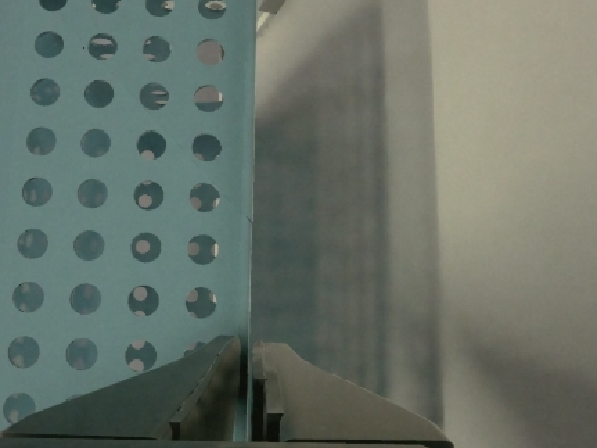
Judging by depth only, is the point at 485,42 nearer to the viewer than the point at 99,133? yep
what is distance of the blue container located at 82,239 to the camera 0.265m
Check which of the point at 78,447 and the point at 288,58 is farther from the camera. the point at 288,58
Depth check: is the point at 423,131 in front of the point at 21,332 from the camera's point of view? nope
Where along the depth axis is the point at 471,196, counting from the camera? 0.160m
